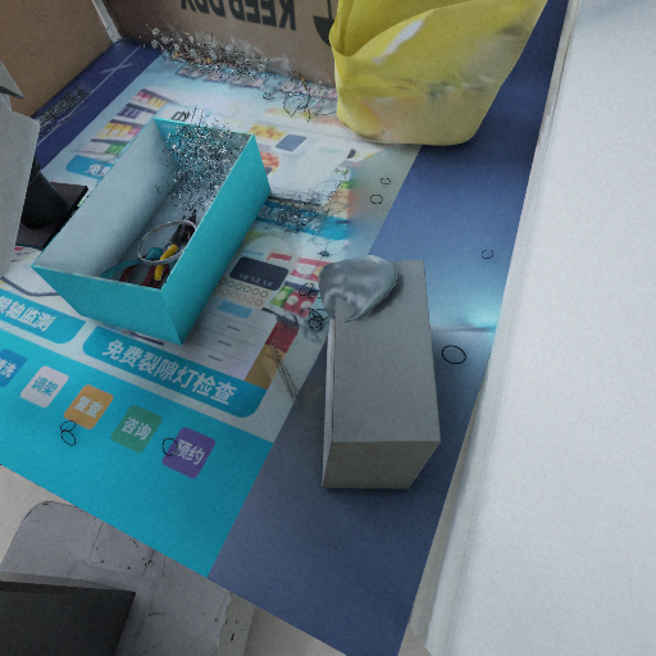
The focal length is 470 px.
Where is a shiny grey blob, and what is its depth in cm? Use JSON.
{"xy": [341, 277], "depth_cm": 44.4}
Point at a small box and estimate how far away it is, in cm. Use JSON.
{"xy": [374, 429], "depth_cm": 36.7}
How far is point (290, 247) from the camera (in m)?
0.634
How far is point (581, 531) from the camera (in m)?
0.239
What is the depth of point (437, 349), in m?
0.526
